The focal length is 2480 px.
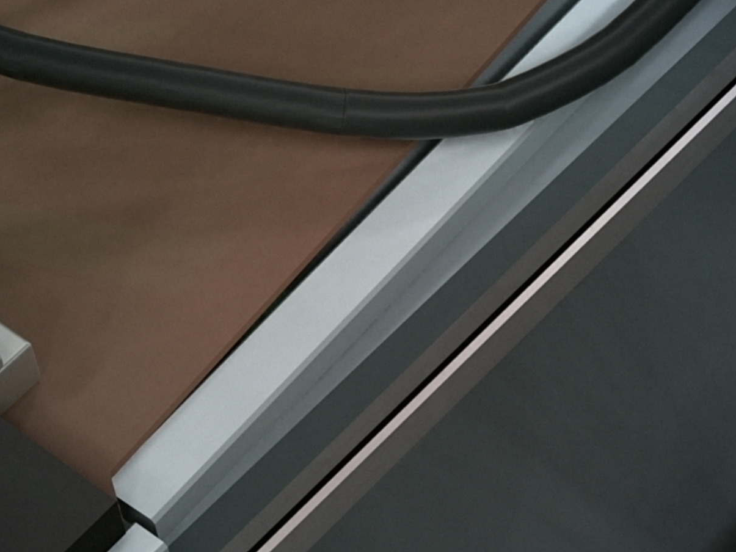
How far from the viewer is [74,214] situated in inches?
22.37

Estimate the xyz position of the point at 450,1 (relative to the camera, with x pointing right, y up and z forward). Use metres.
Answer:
(0.020, 0.067, 0.601)

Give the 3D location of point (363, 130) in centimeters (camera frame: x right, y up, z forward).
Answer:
(-0.1, 3.3, 56.0)

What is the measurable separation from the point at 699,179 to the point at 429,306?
1003 millimetres

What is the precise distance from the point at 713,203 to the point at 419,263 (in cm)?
99.2

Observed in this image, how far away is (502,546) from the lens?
1.392 m

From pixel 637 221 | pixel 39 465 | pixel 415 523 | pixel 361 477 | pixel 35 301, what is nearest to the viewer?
pixel 39 465

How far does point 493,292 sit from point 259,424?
8.3 cm

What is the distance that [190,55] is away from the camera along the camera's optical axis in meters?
0.596

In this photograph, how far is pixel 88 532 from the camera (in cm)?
50.6

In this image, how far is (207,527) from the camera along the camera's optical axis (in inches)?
21.05

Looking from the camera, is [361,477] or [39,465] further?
[361,477]

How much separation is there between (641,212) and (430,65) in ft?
0.271

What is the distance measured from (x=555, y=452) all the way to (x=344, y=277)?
887 millimetres

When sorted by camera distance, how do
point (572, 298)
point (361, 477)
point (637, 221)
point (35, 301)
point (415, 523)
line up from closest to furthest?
1. point (35, 301)
2. point (361, 477)
3. point (637, 221)
4. point (415, 523)
5. point (572, 298)

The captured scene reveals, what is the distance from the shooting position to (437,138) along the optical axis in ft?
1.941

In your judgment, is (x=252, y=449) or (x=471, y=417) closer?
(x=252, y=449)

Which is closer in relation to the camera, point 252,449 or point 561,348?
point 252,449

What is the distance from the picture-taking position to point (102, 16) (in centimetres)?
60.7

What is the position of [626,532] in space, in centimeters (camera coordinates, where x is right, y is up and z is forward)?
(14.5, -14.4, 139.2)

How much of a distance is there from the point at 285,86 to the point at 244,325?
0.056 meters

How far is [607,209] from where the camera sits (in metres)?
0.628

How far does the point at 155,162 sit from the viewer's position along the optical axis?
0.576 metres
